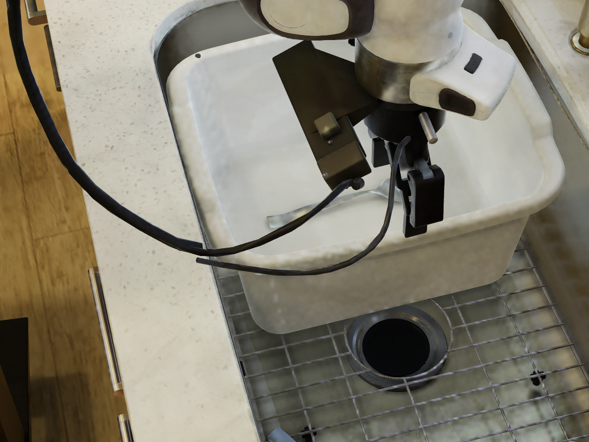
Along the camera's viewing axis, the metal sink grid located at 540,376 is 1.2 m out.
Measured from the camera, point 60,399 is 2.0 m away.
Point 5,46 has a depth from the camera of 2.6 m.
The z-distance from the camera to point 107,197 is 0.9 m.
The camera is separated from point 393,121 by 1.0 m.
